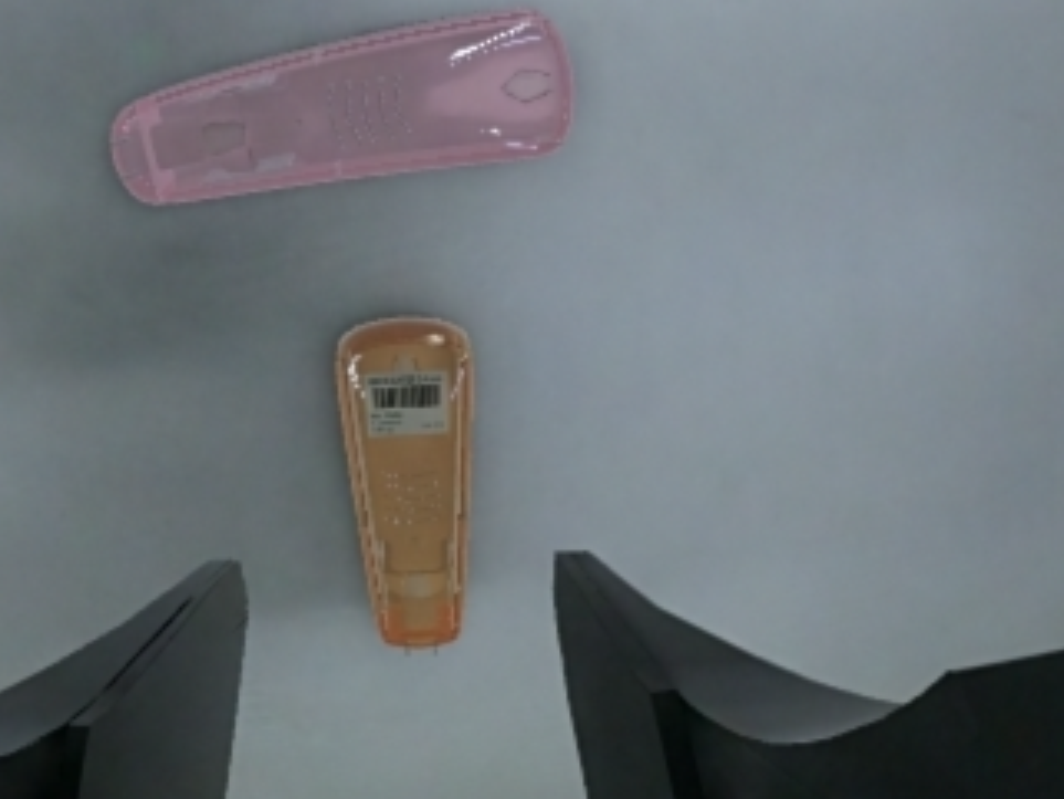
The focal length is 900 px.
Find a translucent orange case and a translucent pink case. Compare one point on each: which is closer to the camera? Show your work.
Translucent orange case: pixel (422, 525), depth ≈ 20.3 cm
Translucent pink case: pixel (445, 117), depth ≈ 15.5 cm
Depths: 15.5 < 20.3
Closer: translucent pink case
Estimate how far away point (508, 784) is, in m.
0.274
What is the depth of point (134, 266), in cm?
18.1
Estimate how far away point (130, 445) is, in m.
0.204
